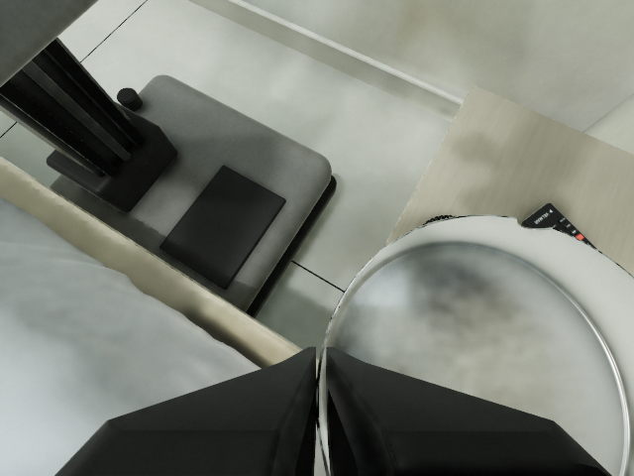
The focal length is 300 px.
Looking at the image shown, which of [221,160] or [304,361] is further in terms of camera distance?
[221,160]

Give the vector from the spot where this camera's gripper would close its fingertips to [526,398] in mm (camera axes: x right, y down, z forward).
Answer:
(75, 16, 9)

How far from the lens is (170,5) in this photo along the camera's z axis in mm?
1017

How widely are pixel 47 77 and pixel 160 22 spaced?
857mm

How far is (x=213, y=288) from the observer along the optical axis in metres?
0.526

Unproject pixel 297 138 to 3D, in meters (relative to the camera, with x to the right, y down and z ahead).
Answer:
(-0.055, -0.285, 0.859)

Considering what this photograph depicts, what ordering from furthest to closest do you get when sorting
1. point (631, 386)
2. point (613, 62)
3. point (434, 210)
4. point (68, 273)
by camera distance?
point (613, 62) > point (434, 210) > point (68, 273) > point (631, 386)

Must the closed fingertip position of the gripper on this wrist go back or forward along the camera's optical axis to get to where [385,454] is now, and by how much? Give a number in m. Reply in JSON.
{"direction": "back", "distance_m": 0.074}

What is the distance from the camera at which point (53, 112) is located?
0.385 meters

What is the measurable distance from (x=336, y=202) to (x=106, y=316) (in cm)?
59.9

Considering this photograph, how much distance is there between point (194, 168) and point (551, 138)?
600 mm

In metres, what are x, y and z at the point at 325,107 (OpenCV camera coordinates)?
(0.025, -0.386, 0.891)

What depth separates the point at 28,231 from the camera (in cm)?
36.3

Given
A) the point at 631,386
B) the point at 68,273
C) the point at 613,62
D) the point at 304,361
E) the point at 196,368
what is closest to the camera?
the point at 304,361

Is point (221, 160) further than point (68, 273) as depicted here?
Yes

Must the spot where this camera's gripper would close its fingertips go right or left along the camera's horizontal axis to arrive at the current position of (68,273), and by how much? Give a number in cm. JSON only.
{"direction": "left", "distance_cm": 26.0}

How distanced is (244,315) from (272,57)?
872mm

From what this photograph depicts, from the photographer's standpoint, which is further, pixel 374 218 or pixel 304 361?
pixel 374 218

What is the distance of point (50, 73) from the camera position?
36.1 cm

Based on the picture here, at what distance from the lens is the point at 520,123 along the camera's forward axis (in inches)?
17.09

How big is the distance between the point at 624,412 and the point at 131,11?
1.422 metres

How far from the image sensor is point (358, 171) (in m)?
0.828

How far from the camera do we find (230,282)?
524 mm

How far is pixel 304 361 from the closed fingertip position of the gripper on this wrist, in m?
0.036

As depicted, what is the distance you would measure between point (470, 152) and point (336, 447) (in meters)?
0.438

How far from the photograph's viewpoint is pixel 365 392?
42mm

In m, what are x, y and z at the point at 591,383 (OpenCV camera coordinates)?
(0.102, 0.054, 0.112)
